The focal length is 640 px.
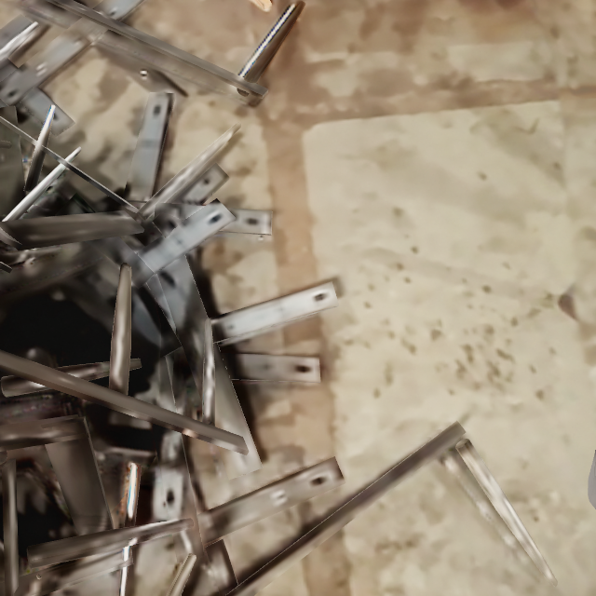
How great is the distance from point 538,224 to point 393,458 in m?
0.29

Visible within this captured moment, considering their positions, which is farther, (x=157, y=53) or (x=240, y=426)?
(x=157, y=53)

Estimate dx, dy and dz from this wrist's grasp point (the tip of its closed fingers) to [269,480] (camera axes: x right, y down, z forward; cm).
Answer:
(-2.2, 16.1, 53.5)

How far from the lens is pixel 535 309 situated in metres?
0.65

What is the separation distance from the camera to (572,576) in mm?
581

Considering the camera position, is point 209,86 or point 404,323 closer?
point 404,323

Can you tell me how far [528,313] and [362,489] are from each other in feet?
0.80

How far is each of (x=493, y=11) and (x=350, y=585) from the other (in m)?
0.65

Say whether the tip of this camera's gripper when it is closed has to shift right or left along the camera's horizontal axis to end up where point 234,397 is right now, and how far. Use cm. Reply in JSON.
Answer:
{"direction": "left", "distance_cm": 5.6}

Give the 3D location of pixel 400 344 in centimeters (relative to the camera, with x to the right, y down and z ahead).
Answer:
(10.4, 4.7, 64.2)

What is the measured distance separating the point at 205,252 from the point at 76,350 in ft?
0.55

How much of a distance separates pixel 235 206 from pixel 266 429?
0.24m

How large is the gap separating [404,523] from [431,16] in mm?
569

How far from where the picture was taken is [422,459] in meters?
0.60

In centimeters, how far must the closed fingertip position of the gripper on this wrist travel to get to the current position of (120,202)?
55.1

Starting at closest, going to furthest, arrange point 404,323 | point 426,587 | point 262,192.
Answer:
point 426,587
point 404,323
point 262,192

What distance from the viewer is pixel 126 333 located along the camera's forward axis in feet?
1.49

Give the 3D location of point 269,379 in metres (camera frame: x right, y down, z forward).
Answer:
(-0.028, 0.080, 0.621)

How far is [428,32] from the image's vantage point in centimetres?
74.5

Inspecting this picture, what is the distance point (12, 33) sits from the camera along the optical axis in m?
0.74

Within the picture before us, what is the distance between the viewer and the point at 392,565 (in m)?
0.58

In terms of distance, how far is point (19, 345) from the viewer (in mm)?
563

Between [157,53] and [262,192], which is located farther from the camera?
[157,53]

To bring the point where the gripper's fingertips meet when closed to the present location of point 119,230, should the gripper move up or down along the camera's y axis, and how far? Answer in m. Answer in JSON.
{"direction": "up", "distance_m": 0.075}

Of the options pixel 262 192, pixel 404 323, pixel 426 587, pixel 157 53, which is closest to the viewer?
pixel 426 587

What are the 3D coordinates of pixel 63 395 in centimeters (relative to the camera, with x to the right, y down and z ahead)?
(-21.0, 8.7, 57.0)

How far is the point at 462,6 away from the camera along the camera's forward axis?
0.75 meters
